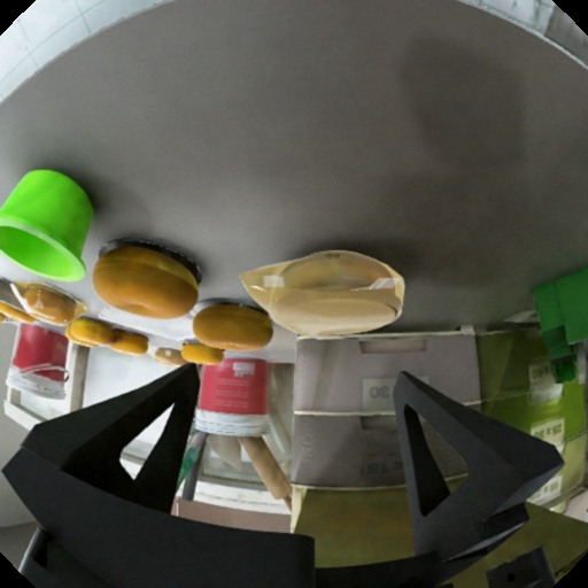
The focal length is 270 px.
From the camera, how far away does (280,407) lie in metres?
0.685

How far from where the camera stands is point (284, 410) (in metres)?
0.681

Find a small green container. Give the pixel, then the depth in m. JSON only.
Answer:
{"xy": [45, 213], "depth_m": 0.082}

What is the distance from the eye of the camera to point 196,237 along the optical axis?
15.7cm

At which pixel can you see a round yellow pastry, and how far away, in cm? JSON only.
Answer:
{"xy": [218, 315], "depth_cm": 24.6}

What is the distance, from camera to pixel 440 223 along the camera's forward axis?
0.133 meters

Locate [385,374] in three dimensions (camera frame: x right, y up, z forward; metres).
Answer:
(0.111, -0.098, 0.304)

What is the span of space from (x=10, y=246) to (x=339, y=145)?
0.613ft

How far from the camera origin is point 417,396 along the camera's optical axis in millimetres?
88

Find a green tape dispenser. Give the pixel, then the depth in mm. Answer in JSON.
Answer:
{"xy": [564, 316], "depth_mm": 163}

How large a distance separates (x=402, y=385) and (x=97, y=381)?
101.4 cm

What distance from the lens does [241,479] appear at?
2.002 feet

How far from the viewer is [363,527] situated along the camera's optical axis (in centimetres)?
15.9

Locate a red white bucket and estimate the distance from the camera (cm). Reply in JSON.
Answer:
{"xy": [230, 410], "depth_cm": 52.3}

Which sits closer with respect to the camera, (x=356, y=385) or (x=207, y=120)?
(x=207, y=120)

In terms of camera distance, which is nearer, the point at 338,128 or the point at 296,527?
the point at 338,128

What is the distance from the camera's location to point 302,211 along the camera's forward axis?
0.440 ft

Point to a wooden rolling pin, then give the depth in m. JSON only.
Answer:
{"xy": [273, 476], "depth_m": 0.492}

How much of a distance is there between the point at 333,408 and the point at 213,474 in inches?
22.15

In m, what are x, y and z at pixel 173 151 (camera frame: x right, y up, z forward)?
(-0.051, 0.060, 0.095)

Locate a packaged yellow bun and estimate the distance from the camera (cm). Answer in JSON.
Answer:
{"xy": [370, 298], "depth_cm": 14.2}

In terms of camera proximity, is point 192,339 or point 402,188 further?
point 192,339

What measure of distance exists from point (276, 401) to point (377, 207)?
26.11 inches
